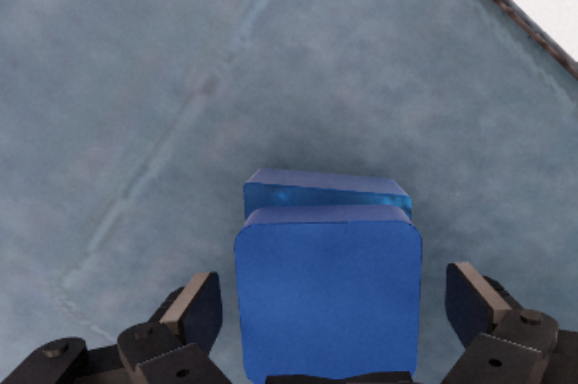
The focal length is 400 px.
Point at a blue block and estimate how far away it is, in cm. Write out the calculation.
Pixel: (294, 281)
Endpoints: (236, 277), (420, 277)
Apparent size = 420 - 236 = 184 px
Actual size ~ 6.2 cm
Depth = focal length * actual size / apparent size = 400 * 6.2 / 184 = 13.5 cm
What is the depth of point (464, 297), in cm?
12.8
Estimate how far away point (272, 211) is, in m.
0.144
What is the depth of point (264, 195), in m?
0.151
